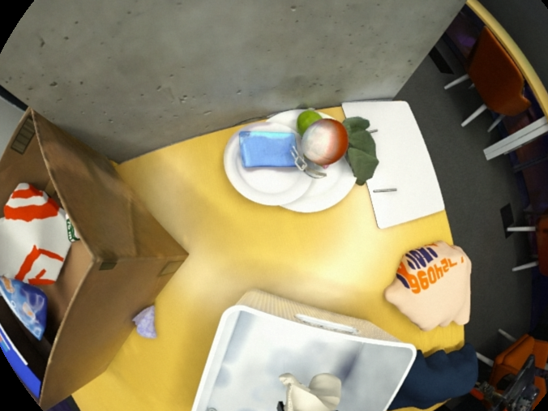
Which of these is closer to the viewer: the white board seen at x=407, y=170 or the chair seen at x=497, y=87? white board
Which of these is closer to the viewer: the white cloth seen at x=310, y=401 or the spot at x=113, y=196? white cloth seen at x=310, y=401
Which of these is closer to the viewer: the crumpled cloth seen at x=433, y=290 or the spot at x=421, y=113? crumpled cloth seen at x=433, y=290
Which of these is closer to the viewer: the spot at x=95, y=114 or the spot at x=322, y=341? spot at x=95, y=114
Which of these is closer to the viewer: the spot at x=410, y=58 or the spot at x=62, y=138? spot at x=62, y=138
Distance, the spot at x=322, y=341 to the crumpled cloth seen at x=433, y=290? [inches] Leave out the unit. 9.7
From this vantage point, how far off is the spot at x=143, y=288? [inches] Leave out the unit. 12.2
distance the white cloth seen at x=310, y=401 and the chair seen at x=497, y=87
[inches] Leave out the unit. 72.6
